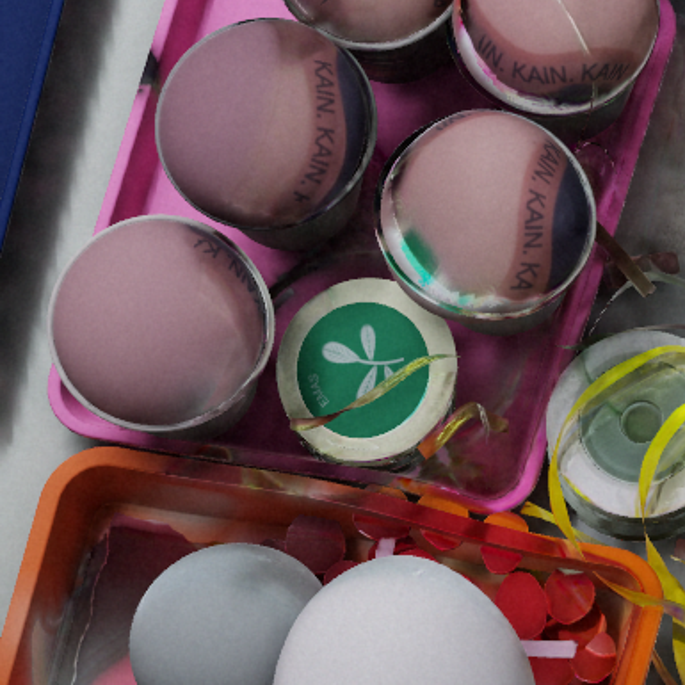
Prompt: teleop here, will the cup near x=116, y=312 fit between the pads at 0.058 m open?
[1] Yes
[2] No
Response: 2

